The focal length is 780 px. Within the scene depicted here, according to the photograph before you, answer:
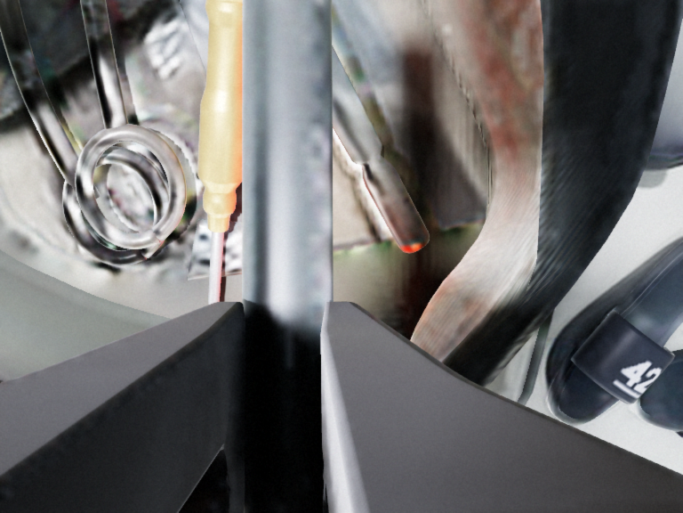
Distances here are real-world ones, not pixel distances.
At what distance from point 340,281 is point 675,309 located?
2.654ft

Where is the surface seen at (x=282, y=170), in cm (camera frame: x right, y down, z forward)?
(-0.5, -0.8, 7.2)

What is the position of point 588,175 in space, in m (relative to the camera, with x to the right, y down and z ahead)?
(0.033, -0.011, 0.105)

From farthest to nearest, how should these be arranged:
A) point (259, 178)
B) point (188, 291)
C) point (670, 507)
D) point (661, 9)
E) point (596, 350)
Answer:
point (596, 350), point (188, 291), point (661, 9), point (259, 178), point (670, 507)

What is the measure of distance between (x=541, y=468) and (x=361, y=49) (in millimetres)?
158

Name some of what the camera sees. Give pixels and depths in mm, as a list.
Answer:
- metal scissors (12, 20): 157 mm
- slide (632, 348): 868 mm

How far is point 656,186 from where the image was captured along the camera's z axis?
85.4cm

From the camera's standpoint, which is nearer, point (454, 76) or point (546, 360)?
point (454, 76)

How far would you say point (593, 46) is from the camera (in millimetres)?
98

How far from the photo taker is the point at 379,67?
177mm

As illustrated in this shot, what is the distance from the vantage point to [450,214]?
19.4cm

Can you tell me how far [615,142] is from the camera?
0.104m

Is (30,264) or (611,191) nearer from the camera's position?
(611,191)

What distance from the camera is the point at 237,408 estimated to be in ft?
0.222

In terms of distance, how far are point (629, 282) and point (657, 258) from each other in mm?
41

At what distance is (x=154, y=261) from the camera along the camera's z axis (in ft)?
0.606

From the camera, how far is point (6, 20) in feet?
0.513

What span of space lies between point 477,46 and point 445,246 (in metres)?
0.056
